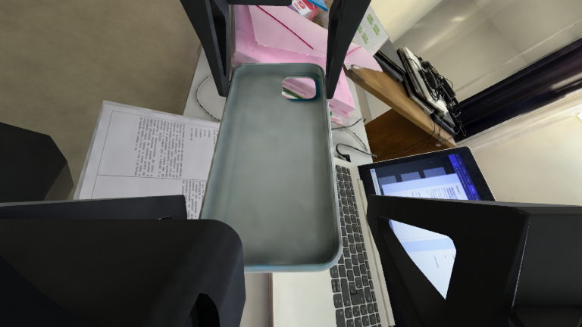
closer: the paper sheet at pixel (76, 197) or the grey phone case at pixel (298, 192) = The grey phone case
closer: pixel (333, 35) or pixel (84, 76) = Pixel (333, 35)
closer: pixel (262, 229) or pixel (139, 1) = Pixel (262, 229)
